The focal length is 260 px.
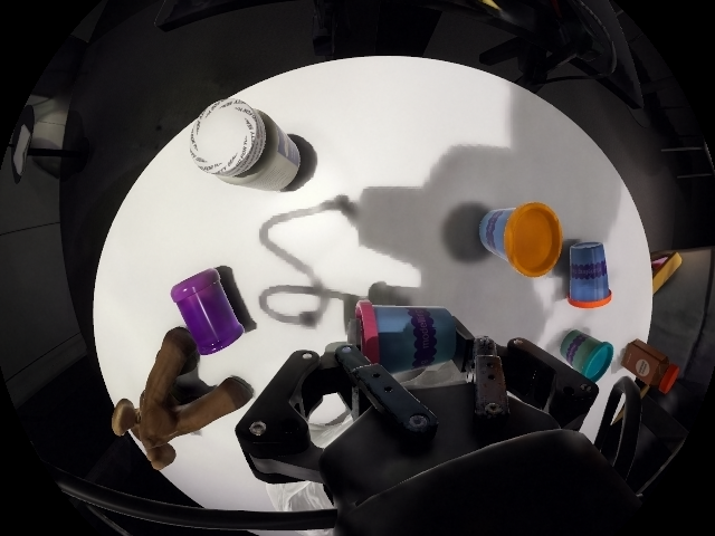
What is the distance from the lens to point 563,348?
0.702 feet

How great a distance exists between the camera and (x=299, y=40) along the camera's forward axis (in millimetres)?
722

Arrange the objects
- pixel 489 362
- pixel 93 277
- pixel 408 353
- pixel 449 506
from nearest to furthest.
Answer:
pixel 449 506
pixel 489 362
pixel 408 353
pixel 93 277

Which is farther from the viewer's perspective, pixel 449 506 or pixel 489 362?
pixel 489 362

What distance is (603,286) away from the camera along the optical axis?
15.8cm

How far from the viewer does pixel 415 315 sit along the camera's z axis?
0.141 m

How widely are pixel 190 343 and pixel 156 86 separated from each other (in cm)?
134.3

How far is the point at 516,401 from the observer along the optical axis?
0.074 metres

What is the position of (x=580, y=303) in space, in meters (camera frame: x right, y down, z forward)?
(0.209, 0.033, 0.174)

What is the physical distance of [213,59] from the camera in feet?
2.370

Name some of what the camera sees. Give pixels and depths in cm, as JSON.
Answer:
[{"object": "blue container", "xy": [588, 260], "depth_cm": 16.5}, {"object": "purple container", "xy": [201, 313], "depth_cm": 16.3}, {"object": "brown toy deer", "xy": [190, 414], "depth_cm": 17.3}]

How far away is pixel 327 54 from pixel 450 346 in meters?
0.286

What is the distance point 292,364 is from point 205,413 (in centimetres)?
16.7

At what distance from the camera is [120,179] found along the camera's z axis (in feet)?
2.730

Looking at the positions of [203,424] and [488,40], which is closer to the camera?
[203,424]

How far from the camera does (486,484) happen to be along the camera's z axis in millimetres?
27

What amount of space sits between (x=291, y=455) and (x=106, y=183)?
1600mm

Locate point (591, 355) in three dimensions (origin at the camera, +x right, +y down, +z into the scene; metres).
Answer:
(0.233, 0.087, 0.167)
